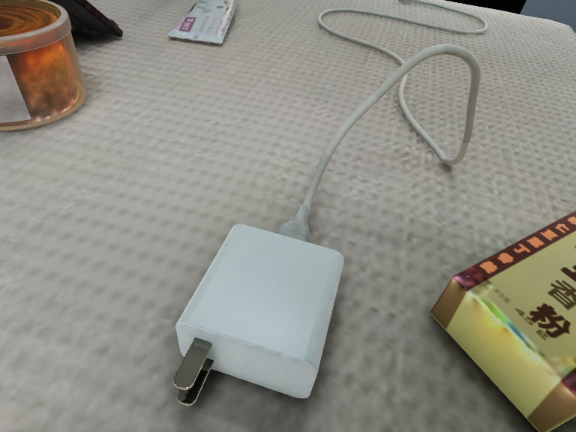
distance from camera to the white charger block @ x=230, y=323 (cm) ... 12.4
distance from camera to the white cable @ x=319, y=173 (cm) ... 19.2
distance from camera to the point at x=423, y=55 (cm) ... 17.4
